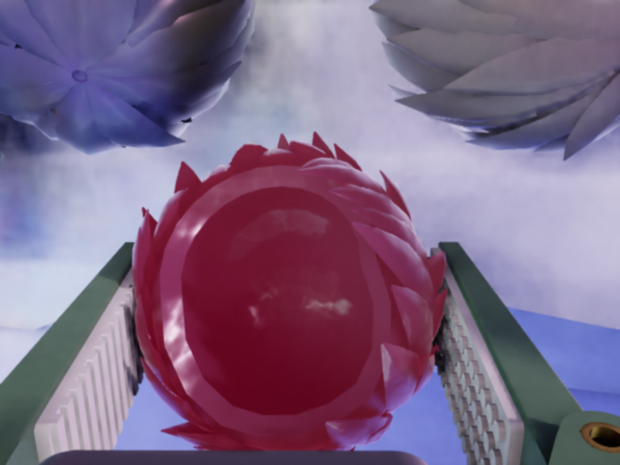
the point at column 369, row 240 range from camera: 11.6 centimeters
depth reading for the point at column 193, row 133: 20.3 centimeters
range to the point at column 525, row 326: 21.9 centimeters
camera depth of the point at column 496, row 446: 10.1 centimeters
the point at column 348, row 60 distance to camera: 18.8 centimeters
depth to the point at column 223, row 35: 13.9 centimeters
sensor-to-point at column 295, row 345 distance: 16.9 centimeters
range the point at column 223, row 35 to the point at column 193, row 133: 6.7 centimeters
